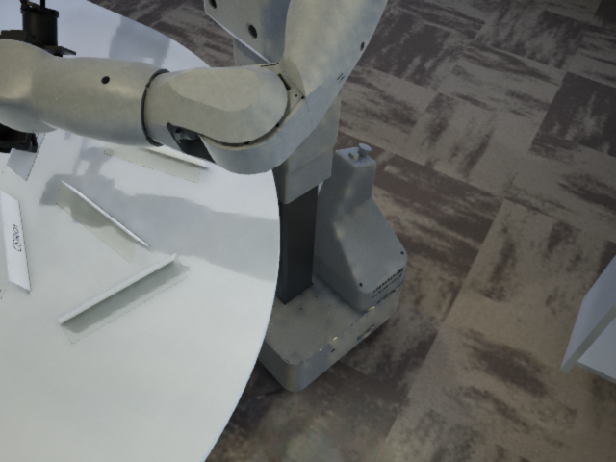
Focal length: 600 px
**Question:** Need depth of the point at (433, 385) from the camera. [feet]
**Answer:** 6.6

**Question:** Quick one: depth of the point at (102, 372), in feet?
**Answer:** 2.9

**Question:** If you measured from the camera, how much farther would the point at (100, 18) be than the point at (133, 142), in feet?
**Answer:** 2.3

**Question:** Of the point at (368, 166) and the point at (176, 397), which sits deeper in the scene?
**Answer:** point at (368, 166)

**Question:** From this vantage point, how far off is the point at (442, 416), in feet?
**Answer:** 6.4

